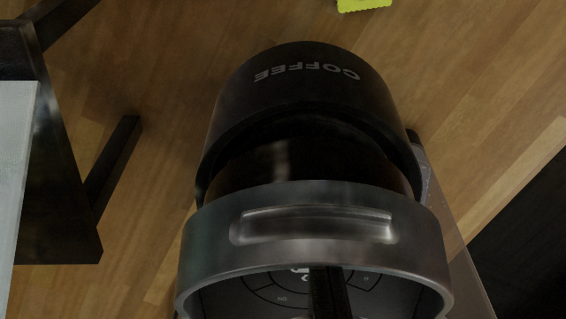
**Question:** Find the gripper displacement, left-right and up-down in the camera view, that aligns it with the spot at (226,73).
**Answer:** Left by 7.4 cm; up by 1.1 cm

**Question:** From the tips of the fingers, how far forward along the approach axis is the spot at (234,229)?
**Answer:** Around 1.4 cm

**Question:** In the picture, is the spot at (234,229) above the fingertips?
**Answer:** Yes

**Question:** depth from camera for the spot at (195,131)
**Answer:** Around 55.5 cm

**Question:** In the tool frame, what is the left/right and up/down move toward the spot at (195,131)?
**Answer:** Left by 11.5 cm; down by 5.8 cm

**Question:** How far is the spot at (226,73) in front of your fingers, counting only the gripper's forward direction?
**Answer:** Around 37.1 cm

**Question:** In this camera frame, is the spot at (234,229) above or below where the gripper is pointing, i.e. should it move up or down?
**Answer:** Up

